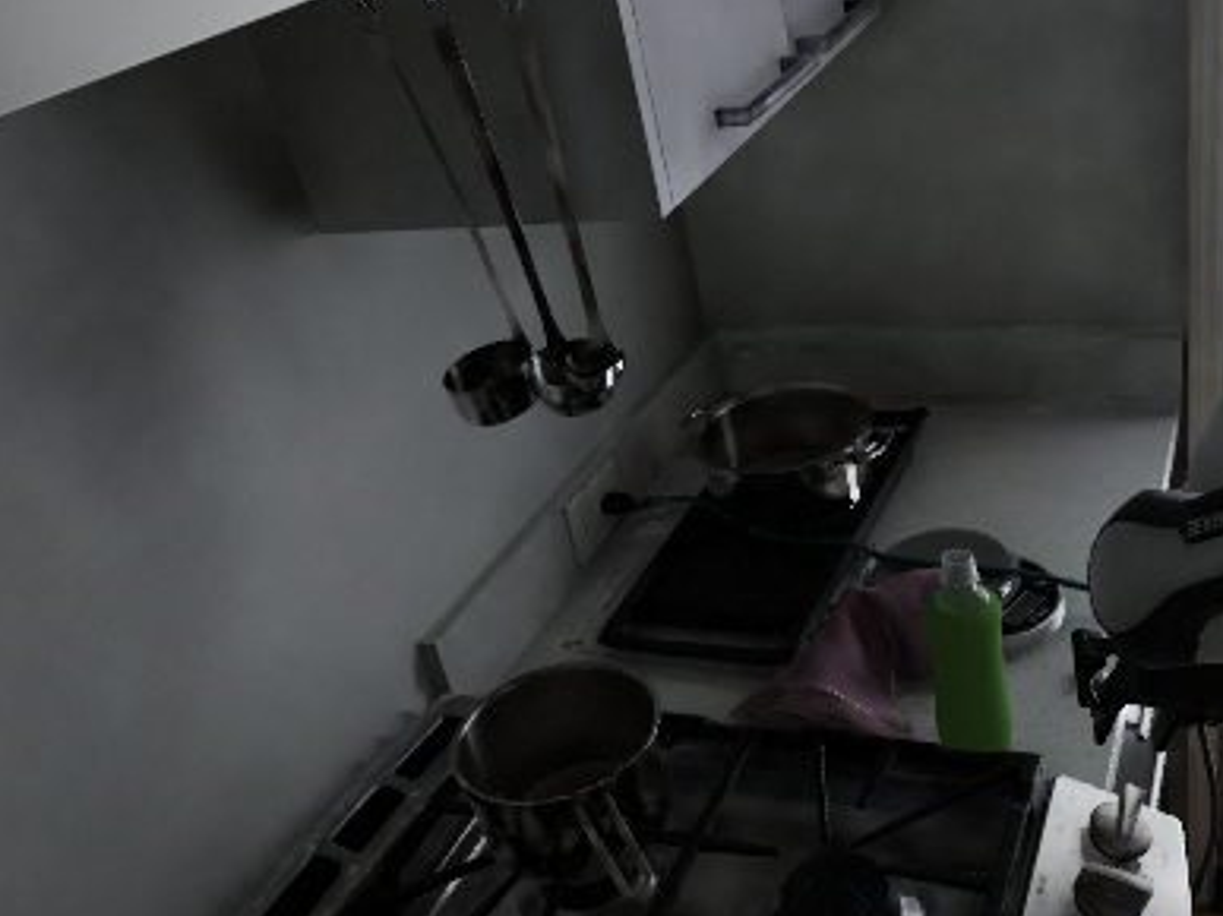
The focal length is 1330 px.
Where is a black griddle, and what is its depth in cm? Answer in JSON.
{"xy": [788, 604], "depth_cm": 139.1}
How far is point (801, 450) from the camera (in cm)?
165.4
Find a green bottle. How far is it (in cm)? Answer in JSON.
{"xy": [959, 639], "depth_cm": 109.3}
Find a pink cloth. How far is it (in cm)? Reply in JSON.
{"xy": [867, 620], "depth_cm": 125.6}
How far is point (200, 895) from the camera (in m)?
1.040
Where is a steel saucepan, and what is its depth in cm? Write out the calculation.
Pixel: (545, 775)
Endpoints: (449, 756), (673, 786)
Apparent size = sqrt((673 - 449)^2 + (786 - 756)^2) = 226 px
Physical size: about 18.0 cm
Distance = focal length * physical size / apparent size = 1330 * 18.0 / 226 = 105.9 cm
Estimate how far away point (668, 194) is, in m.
1.018
